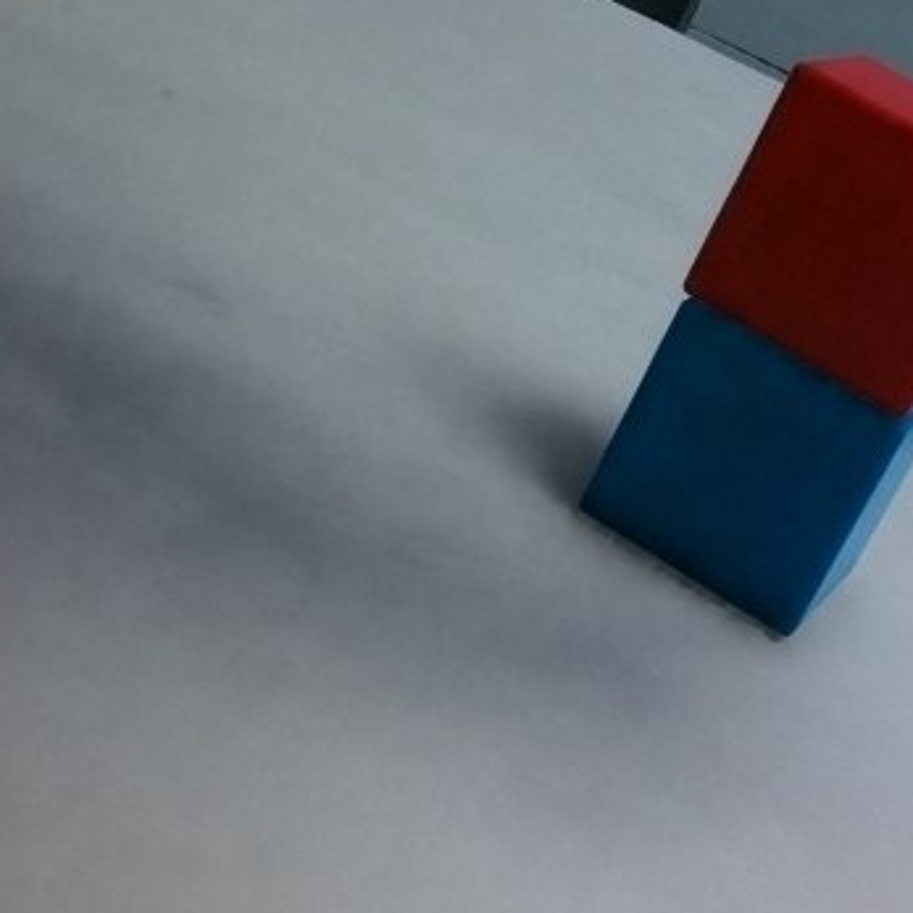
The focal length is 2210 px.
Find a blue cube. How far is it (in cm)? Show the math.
Position in the image: (745, 459)
Edge pixels: (689, 578), (807, 365)
Size in the image = √((807 − 689)² + (578 − 365)²) = 244 px
Actual size ≈ 4.9 cm
Depth = focal length × actual size ÷ size in the image = 2210 × 4.9 ÷ 244 = 44.4 cm
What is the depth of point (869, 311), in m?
0.411
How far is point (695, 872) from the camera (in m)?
0.338
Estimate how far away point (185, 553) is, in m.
0.356
